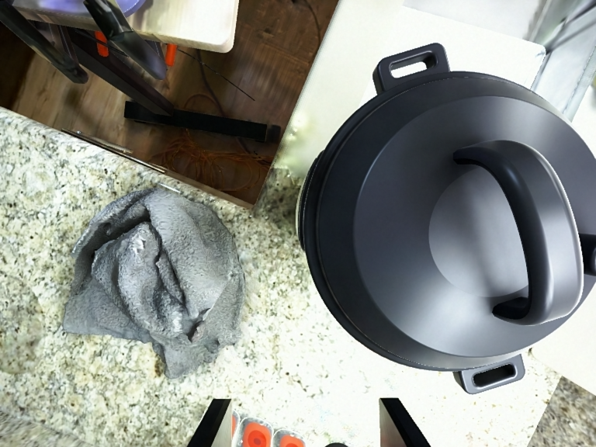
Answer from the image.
tool tip to the gray towel at (x=147, y=263): 33.6 centimetres.
Euclidean distance to the surface at (x=559, y=114) from fingertips: 29.0 centimetres.
Image up/down needed from the tool axis for the surface at (x=522, y=201): Up.
tool tip to the surface at (x=522, y=201) along axis: 3.4 centimetres.
